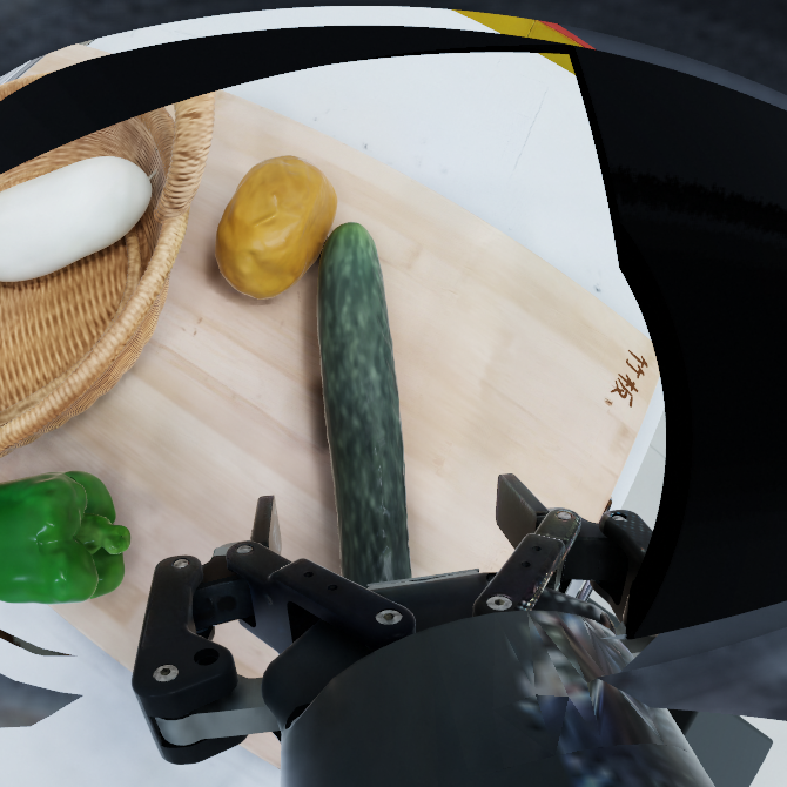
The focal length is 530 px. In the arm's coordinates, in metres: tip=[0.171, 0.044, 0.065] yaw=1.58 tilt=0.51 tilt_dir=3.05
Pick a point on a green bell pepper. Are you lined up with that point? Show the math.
Green bell pepper: at (60, 525)
Where the gripper would land: (375, 501)
Gap right in the image ≈ -0.147 m
Gap up in the image ≈ -0.003 m
Image right, in the arm's axes = (cos(yaw), sin(yaw)) = (cos(1.58), sin(1.58)) = (-0.009, 1.000)
Image up, in the arm's axes = (-sin(yaw), cos(yaw)) = (-1.000, -0.009)
Move = gap right * image right + gap up * image up = -0.147 * (-0.009, 1.000) + (-0.003) * (-1.000, -0.009) = (0.004, -0.147) m
New position = tip + move = (0.171, 0.044) + (0.004, -0.147) = (0.175, -0.103) m
Length of the move = sqrt(0.004^2 + (-0.147)^2) = 0.147 m
Lined up (within 0.02 m)? 0.147 >= 0.02, so no
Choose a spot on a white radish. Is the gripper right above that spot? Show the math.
White radish: at (75, 213)
Where the gripper would land: (375, 501)
Gap right in the image ≈ -0.150 m
Gap up in the image ≈ 0.170 m
Image right, in the arm's axes = (cos(yaw), sin(yaw)) = (cos(1.58), sin(1.58)) = (-0.009, 1.000)
Image up, in the arm's axes = (-sin(yaw), cos(yaw)) = (-1.000, -0.009)
Move = gap right * image right + gap up * image up = -0.150 * (-0.009, 1.000) + 0.170 * (-1.000, -0.009) = (-0.169, -0.152) m
New position = tip + move = (0.171, 0.044) + (-0.169, -0.152) = (0.002, -0.108) m
Length of the move = sqrt((-0.169)^2 + (-0.152)^2) = 0.227 m
Lined up (within 0.02 m)? 0.227 >= 0.02, so no
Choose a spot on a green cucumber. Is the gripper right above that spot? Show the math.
Green cucumber: at (356, 320)
Where the gripper would land: (375, 501)
Gap right in the image ≈ 0.000 m
Gap up in the image ≈ 0.089 m
Image right, in the arm's axes = (cos(yaw), sin(yaw)) = (cos(1.58), sin(1.58)) = (-0.009, 1.000)
Image up, in the arm's axes = (-sin(yaw), cos(yaw)) = (-1.000, -0.009)
Move = gap right * image right + gap up * image up = 0.000 * (-0.009, 1.000) + 0.089 * (-1.000, -0.009) = (-0.089, -0.001) m
New position = tip + move = (0.171, 0.044) + (-0.089, -0.001) = (0.082, 0.043) m
Length of the move = sqrt((-0.089)^2 + (-0.001)^2) = 0.089 m
Lined up (within 0.02 m)? 0.089 >= 0.02, so no
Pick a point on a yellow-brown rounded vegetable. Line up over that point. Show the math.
Yellow-brown rounded vegetable: at (266, 204)
Where the gripper would land: (375, 501)
Gap right in the image ≈ -0.042 m
Gap up in the image ≈ 0.148 m
Image right, in the arm's axes = (cos(yaw), sin(yaw)) = (cos(1.58), sin(1.58)) = (-0.009, 1.000)
Image up, in the arm's axes = (-sin(yaw), cos(yaw)) = (-1.000, -0.009)
Move = gap right * image right + gap up * image up = -0.042 * (-0.009, 1.000) + 0.148 * (-1.000, -0.009) = (-0.148, -0.043) m
New position = tip + move = (0.171, 0.044) + (-0.148, -0.043) = (0.023, 0.001) m
Length of the move = sqrt((-0.148)^2 + (-0.043)^2) = 0.154 m
Lined up already (within 0.02 m)? 0.154 >= 0.02, so no
